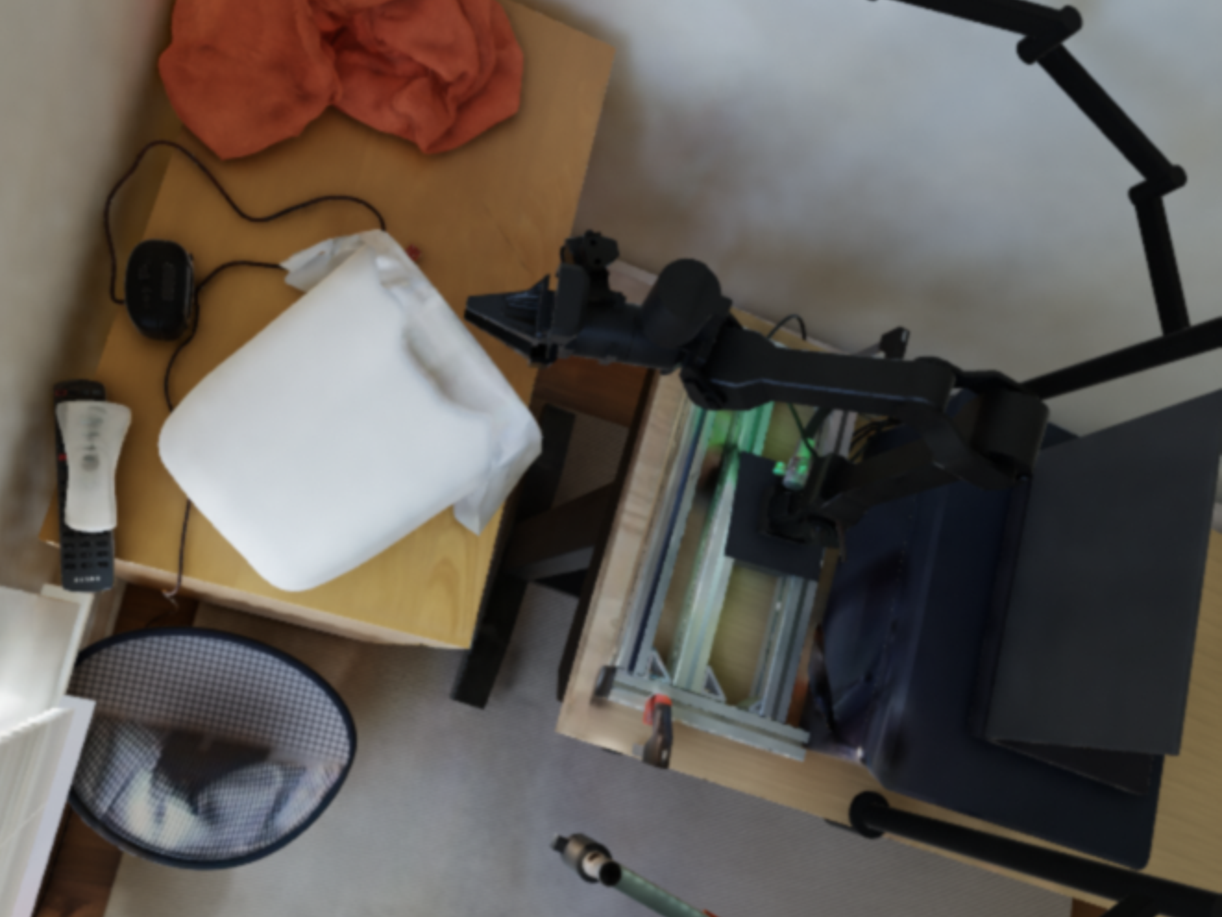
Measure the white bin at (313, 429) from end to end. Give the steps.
Actual span ≈ 23.7 cm
Opposite edges: (201, 513), (415, 370)
Span in pixels = √((415 − 201)² + (513 − 370)²) = 257 px
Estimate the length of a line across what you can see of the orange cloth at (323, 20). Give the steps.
Actual span ≈ 39.6 cm
Opposite edges: (172, 26), (504, 14)
Span in pixels = √((504 − 172)² + (26 − 14)²) = 332 px
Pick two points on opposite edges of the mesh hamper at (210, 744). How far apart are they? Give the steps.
Actual span ≈ 34.0 cm
Opposite edges: (210, 628), (210, 870)
Span in pixels = 870 − 628 = 242 px
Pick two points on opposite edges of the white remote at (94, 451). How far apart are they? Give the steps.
Actual span ≈ 13.0 cm
Opposite edges: (94, 401), (94, 531)
Span in pixels = 531 − 401 = 130 px
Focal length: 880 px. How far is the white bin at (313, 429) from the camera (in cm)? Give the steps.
Depth = focal length × actual span ÷ span in pixels = 880 × 23.7 ÷ 257 = 81.2 cm
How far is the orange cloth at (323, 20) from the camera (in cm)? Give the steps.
Depth = focal length × actual span ÷ span in pixels = 880 × 39.6 ÷ 332 = 105.0 cm
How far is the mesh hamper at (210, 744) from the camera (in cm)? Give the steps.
Depth = focal length × actual span ÷ span in pixels = 880 × 34.0 ÷ 242 = 123.6 cm
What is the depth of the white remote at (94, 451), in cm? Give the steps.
Depth = focal length × actual span ÷ span in pixels = 880 × 13.0 ÷ 130 = 88.0 cm
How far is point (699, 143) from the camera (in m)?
1.392
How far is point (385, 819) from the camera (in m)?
1.687
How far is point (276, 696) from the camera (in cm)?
122.5
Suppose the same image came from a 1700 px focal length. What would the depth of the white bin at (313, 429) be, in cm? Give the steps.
Depth = focal length × actual span ÷ span in pixels = 1700 × 23.7 ÷ 257 = 156.8 cm
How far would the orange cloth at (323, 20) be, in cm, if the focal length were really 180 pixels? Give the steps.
Depth = focal length × actual span ÷ span in pixels = 180 × 39.6 ÷ 332 = 21.5 cm
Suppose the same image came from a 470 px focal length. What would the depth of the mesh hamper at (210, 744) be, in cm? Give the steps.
Depth = focal length × actual span ÷ span in pixels = 470 × 34.0 ÷ 242 = 66.0 cm
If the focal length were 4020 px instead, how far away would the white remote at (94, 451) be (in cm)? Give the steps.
Depth = focal length × actual span ÷ span in pixels = 4020 × 13.0 ÷ 130 = 402.0 cm
